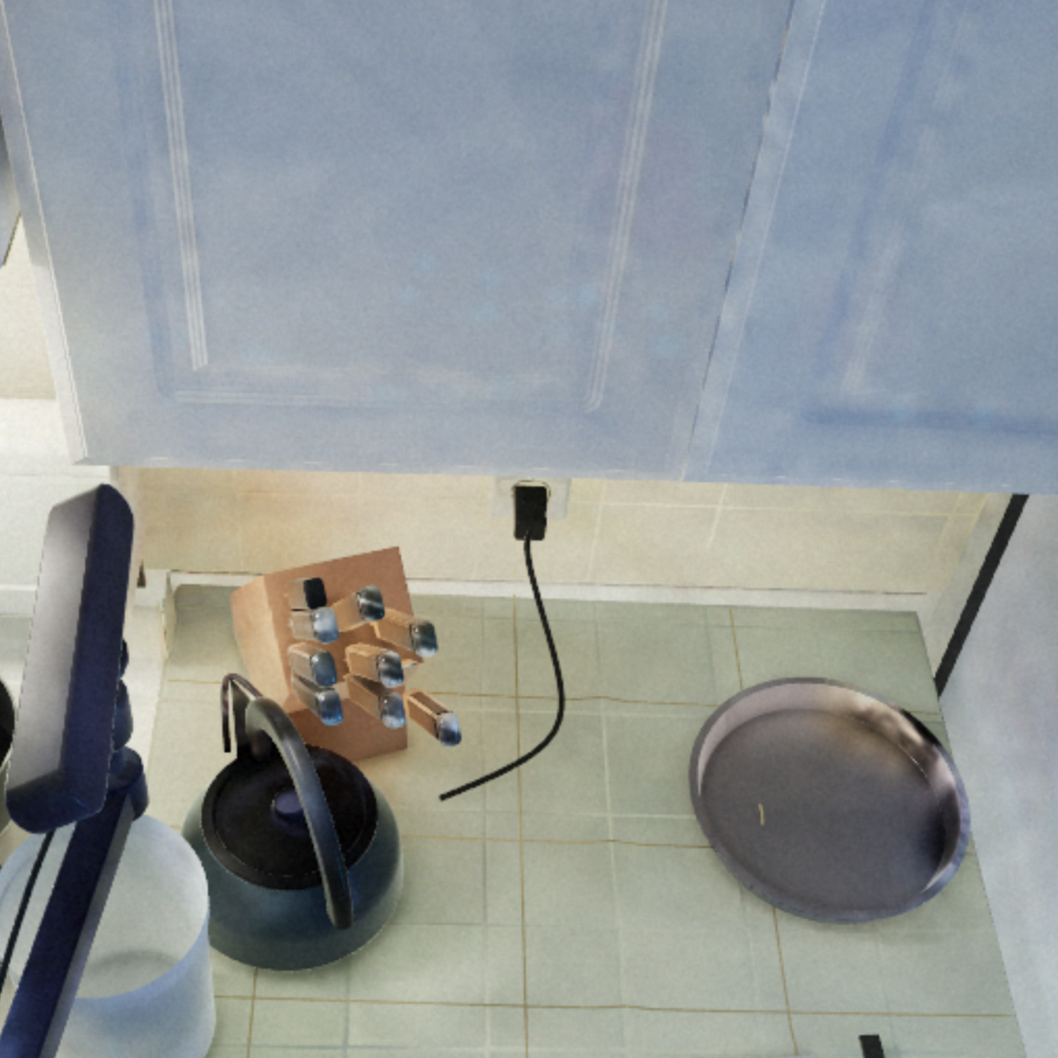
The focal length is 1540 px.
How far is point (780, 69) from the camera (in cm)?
74.8
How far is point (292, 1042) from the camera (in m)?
1.180
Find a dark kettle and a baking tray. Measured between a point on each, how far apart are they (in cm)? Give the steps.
Dark kettle: pixel (275, 851), depth ≈ 117.0 cm
Baking tray: pixel (859, 840), depth ≈ 134.8 cm
Difference in the image plane ≈ 48.2 cm
Depth difference = 134.8 - 117.0 = 17.8 cm
Total distance = √(difference in the image plane² + depth difference²) = √(48.2² + 17.8²) = 51.4 cm
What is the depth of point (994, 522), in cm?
146.9
